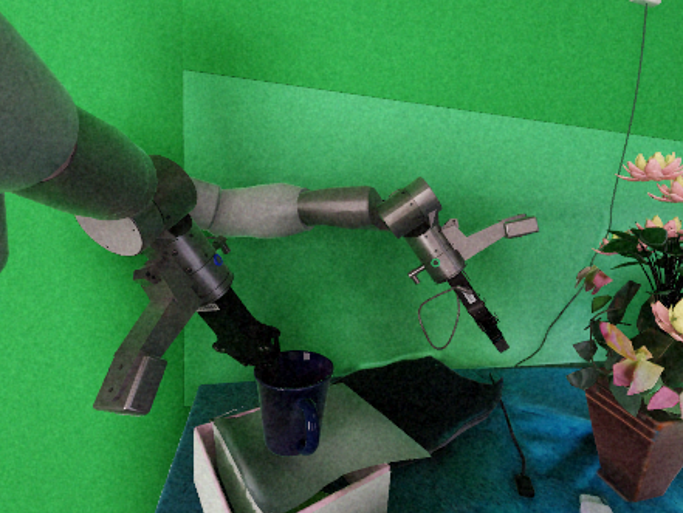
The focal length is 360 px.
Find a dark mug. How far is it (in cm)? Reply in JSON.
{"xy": [305, 374], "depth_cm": 49.2}
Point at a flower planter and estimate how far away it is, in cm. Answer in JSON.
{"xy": [632, 409], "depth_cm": 48.1}
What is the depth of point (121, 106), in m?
0.643
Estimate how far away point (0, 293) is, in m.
0.643
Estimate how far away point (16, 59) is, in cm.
13.5
